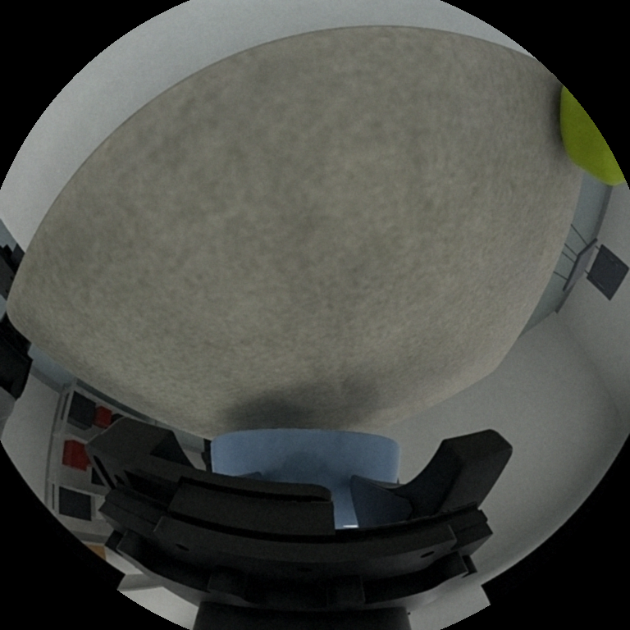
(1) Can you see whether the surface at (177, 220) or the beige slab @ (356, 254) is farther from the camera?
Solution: beige slab @ (356, 254)
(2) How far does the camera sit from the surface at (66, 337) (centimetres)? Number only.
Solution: 8.8
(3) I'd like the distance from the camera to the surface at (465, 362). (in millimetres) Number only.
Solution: 262
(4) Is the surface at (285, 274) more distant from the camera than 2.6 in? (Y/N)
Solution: Y
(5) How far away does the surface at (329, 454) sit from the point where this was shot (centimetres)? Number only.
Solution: 14.1
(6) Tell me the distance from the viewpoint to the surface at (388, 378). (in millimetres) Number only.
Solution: 217
